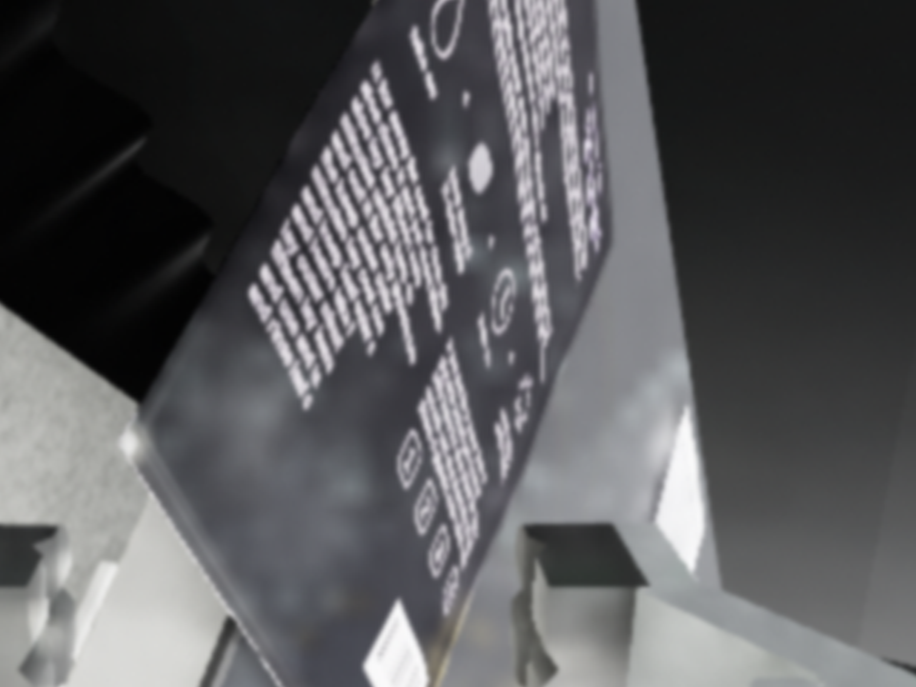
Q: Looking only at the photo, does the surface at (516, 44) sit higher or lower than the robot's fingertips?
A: Higher
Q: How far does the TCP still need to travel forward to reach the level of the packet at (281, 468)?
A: Approx. 42 millimeters
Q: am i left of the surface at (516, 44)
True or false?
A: True
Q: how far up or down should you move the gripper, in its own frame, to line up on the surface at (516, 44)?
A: Up: 56 millimeters
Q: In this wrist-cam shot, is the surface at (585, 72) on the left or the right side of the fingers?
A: Right
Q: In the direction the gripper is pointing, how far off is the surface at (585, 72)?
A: Approx. 160 millimeters
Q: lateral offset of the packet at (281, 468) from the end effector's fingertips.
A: Left: 3 millimeters
